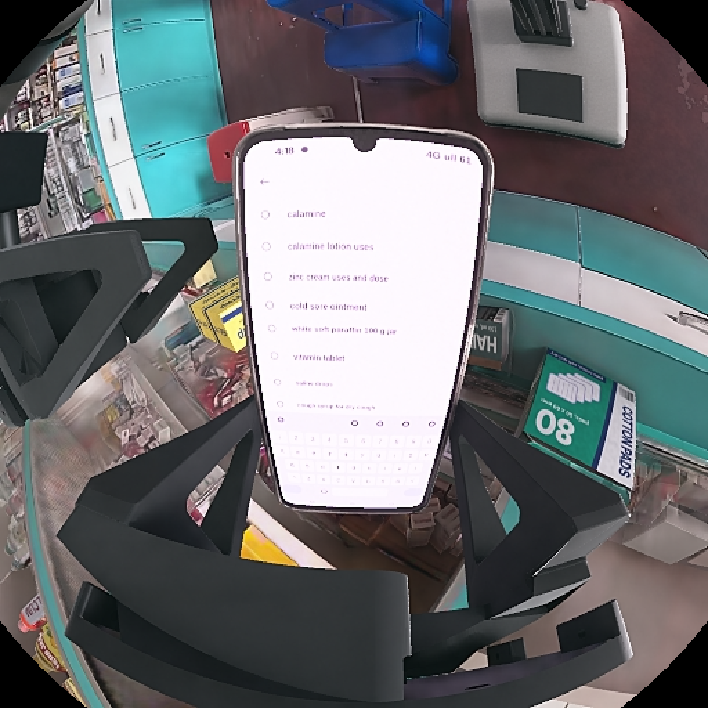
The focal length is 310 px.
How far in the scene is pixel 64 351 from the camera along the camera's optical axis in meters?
0.07

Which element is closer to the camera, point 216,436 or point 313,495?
point 216,436

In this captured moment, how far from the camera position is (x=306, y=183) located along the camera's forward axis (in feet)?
0.25

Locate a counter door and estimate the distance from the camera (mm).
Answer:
(667, 278), 349 mm

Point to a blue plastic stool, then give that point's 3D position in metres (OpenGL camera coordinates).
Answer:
(404, 44), at (0.155, 0.951, -0.585)

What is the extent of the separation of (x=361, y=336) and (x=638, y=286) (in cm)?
52.9

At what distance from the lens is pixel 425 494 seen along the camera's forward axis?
13.5 cm

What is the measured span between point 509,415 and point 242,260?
14.38 inches

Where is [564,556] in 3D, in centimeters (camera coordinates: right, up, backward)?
(4.8, -4.6, -4.7)

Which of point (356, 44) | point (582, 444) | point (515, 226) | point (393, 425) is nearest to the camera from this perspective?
point (393, 425)

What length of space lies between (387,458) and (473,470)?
0.122 ft

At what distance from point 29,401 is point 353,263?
5.02 inches

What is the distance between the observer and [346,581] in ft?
0.12

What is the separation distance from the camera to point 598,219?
0.64 m

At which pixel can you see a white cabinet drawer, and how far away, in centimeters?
(524,275), 36.8 centimeters

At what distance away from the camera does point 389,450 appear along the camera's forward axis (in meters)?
0.12

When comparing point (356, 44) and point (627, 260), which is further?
point (356, 44)

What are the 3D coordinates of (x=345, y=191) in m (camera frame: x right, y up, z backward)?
(-0.003, 0.045, -0.077)

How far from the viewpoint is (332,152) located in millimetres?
72

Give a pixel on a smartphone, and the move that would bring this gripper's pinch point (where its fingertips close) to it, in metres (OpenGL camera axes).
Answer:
(333, 198), offset (-0.007, 0.066, 0.041)

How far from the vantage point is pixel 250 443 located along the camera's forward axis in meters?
0.11
